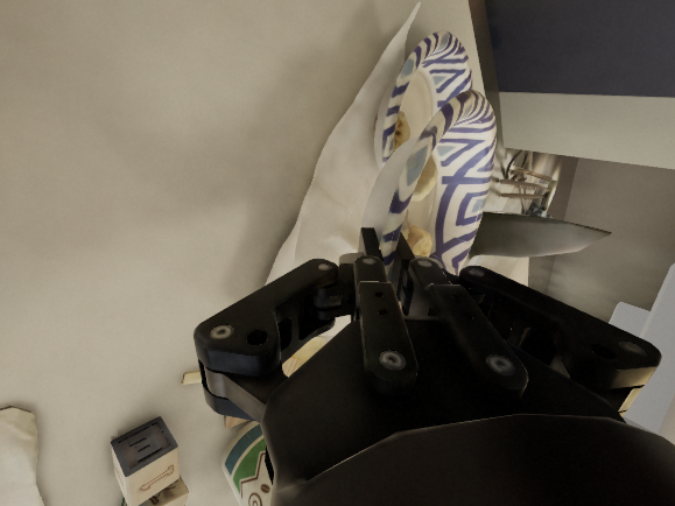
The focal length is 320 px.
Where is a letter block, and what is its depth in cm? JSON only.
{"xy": [146, 444], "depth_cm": 19.9}
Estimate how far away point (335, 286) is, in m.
0.119
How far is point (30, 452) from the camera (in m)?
0.165
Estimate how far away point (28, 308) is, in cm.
14.6
